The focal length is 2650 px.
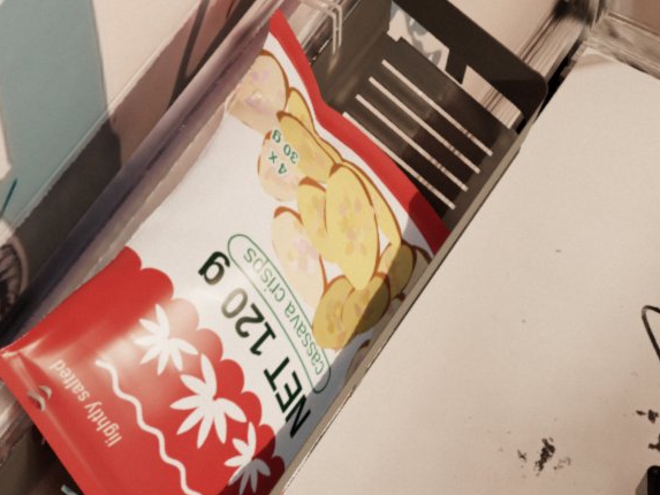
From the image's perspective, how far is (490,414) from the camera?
5.772 feet

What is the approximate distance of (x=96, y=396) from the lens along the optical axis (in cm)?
125.8

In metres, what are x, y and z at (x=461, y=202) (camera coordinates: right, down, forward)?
(0.073, -0.025, 1.463)

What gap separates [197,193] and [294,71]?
10.6 centimetres

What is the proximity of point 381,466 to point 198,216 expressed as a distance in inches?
18.82

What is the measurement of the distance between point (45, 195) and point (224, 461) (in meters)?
0.162

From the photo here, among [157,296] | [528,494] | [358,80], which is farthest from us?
[528,494]

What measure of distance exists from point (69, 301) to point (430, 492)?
1.722ft

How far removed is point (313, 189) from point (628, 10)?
2.404ft

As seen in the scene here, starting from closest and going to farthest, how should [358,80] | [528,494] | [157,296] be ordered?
[157,296]
[358,80]
[528,494]

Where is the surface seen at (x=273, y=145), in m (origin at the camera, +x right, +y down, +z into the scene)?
(-0.028, -0.051, 1.327)

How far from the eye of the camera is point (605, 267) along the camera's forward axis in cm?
183.4

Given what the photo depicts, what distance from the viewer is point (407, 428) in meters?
1.750

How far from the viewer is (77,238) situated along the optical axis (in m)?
1.311

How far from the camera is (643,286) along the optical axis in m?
1.827

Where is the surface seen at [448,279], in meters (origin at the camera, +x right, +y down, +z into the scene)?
(0.082, 0.022, 1.823)

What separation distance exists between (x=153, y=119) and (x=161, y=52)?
0.045 meters

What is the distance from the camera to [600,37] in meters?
2.006

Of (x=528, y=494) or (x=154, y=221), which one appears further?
(x=528, y=494)

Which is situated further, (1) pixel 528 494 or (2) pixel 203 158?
(1) pixel 528 494

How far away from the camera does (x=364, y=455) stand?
1737 mm

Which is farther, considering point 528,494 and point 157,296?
point 528,494

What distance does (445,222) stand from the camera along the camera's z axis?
4.769ft
